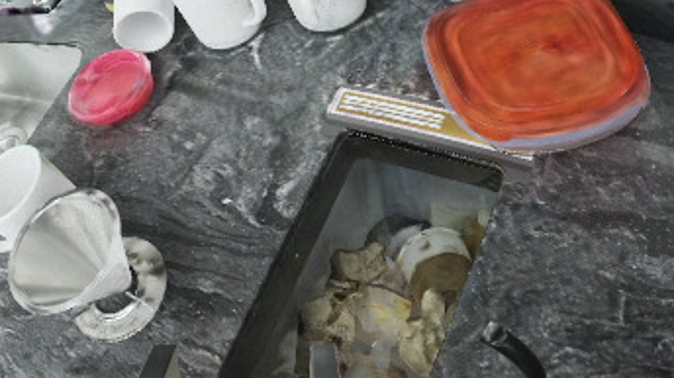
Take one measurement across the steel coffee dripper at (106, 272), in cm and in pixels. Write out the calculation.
Actual size ~ 13.2 cm
Edges: (20, 229), (162, 300)
Apparent size = sqrt((162 - 20)**2 + (300 - 229)**2) = 159 px
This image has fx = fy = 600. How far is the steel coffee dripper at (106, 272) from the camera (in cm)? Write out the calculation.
Depth = focal length * actual size / apparent size = 600 * 13.2 / 159 = 49.8 cm
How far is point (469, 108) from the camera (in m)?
0.408
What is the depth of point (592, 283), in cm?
38.1
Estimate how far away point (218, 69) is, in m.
0.581
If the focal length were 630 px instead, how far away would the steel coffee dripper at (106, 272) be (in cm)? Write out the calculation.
Depth = focal length * actual size / apparent size = 630 * 13.2 / 159 = 52.3 cm
